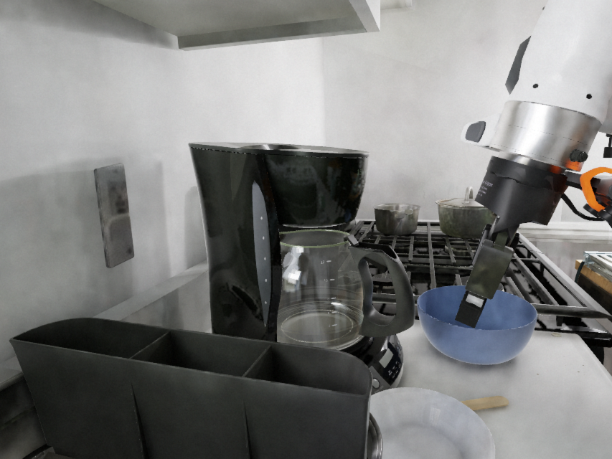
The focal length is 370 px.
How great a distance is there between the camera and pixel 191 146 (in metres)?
0.449

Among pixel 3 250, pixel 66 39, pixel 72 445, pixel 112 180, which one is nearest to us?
pixel 72 445

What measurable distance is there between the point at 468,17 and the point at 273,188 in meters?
1.237

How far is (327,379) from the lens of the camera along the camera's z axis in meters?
0.291

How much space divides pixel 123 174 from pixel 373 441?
455mm

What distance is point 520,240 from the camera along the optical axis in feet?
3.399

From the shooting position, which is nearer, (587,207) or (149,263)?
(587,207)

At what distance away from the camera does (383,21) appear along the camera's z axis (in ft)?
4.412

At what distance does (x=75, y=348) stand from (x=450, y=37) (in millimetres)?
1415

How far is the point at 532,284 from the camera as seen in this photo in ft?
2.723

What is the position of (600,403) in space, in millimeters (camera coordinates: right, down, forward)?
(353, 208, 423)

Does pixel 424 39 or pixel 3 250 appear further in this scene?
pixel 424 39

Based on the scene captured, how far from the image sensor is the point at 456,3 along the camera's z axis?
1.259m

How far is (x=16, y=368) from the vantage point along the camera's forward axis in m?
0.381

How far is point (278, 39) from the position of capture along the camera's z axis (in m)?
0.576

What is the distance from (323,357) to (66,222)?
1.150ft

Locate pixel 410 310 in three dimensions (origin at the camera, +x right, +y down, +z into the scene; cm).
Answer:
(12.6, 9.7, 44.1)
